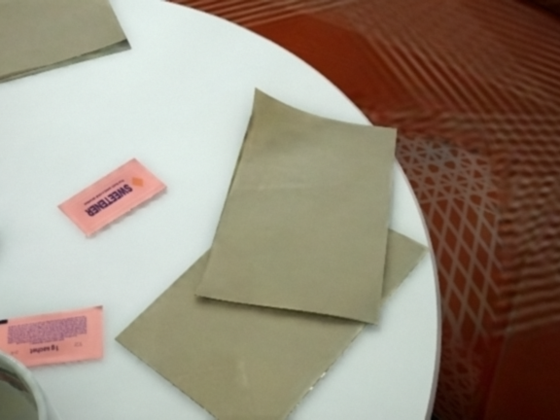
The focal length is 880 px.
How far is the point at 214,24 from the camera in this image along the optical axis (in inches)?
27.17

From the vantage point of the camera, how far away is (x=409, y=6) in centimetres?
113.2

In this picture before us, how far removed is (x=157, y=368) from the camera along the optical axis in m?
0.48

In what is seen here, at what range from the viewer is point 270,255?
0.53 meters

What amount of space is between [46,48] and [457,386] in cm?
47.6

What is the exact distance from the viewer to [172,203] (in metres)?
0.57

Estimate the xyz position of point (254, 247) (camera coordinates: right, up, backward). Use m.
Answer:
(-0.016, -0.023, -0.537)

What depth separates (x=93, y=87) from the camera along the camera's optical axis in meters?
0.64

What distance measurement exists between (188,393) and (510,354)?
42.7 centimetres

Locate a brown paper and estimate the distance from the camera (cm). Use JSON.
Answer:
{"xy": [331, 263], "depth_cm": 52.8}

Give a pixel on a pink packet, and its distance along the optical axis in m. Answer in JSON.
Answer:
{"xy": [104, 210], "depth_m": 0.559}

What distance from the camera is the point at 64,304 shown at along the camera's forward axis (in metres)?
0.51

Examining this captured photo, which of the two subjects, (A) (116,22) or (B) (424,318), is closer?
(B) (424,318)

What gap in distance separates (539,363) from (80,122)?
0.47 metres

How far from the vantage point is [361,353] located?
1.613 ft

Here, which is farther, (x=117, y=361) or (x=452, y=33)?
(x=452, y=33)

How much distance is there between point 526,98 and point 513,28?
13.0 cm

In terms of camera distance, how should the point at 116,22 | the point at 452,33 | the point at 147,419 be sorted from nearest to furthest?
the point at 147,419
the point at 116,22
the point at 452,33

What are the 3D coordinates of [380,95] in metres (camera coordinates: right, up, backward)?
(0.118, 0.134, -1.030)
